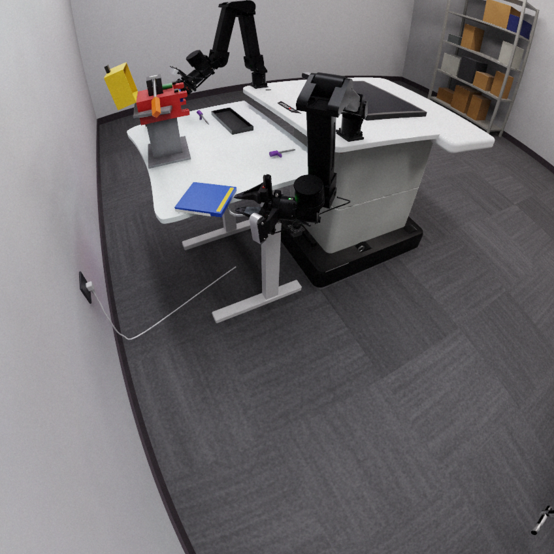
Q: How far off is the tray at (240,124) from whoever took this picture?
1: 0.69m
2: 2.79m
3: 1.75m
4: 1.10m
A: 4
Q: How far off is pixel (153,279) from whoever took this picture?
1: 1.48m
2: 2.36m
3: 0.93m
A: 1
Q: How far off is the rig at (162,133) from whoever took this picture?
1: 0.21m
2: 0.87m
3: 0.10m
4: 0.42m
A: 2
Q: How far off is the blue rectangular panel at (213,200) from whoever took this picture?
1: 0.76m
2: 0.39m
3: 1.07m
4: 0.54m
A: 1
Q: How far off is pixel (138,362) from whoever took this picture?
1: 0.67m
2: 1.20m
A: 2
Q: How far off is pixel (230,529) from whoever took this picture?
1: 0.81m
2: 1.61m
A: 1
